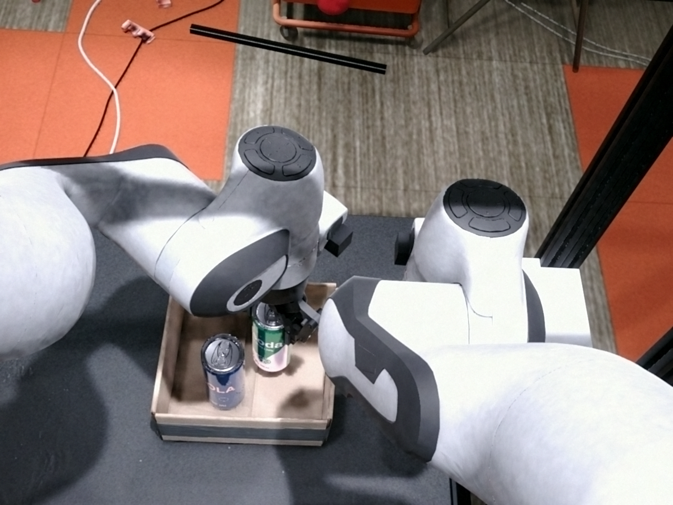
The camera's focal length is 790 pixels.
please estimate depth for the blue can at pixel <221, 374>
Tell me briefly.
Answer:
Close to 94.2 centimetres.
Does the blue can at pixel <221, 374> stretch wider than 9 centimetres? Yes or no?
Answer:
no
